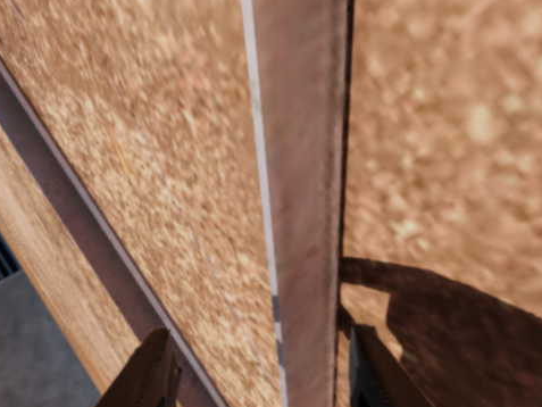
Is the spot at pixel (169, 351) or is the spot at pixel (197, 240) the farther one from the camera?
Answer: The spot at pixel (197, 240) is the farther one.
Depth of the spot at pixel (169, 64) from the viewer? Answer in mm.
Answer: Approximately 131 mm.
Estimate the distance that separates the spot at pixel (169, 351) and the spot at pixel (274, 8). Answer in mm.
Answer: Best guess: 76 mm.
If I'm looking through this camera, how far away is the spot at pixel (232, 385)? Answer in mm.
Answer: Depth: 261 mm.
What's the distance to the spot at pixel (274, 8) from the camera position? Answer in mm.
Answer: 62 mm from the camera.
